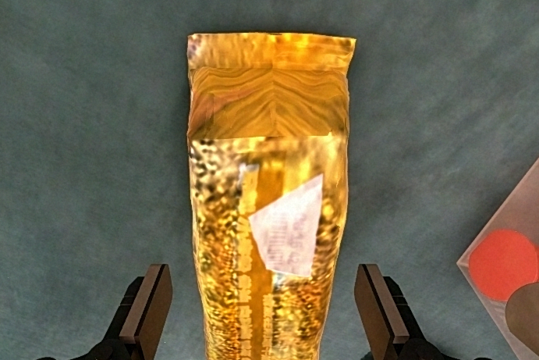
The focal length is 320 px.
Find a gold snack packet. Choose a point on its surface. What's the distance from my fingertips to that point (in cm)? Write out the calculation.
Where the fingertips would meet: pixel (263, 269), depth ≈ 15.0 cm
Gold snack packet: pixel (275, 316), depth ≈ 12.1 cm
Ahead = object depth - fingertip depth = 12.1 - 15.0 = -2.9 cm
Right of the fingertips ≈ 0.5 cm
Down from the fingertips ≈ 1.0 cm
Distance = √(ahead² + right² + down²) = √((-2.9)² + 0.5² + 1.0²) = 3.1 cm
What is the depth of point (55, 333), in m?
0.206
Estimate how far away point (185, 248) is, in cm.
17.2
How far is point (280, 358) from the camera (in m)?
0.133
